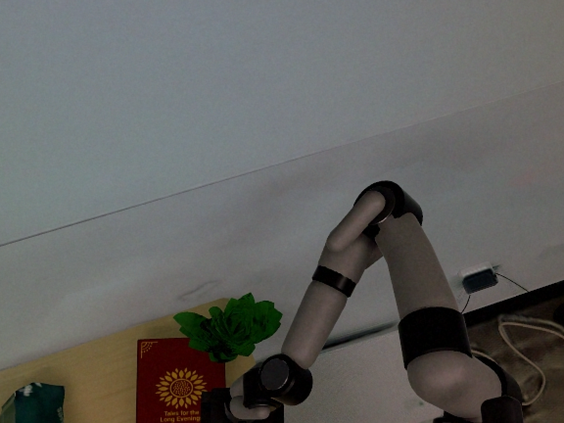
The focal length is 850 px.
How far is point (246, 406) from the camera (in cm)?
127.8
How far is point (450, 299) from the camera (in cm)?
112.3
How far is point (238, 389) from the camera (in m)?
1.313
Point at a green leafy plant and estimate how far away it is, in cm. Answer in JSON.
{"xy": [243, 322], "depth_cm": 160.2}
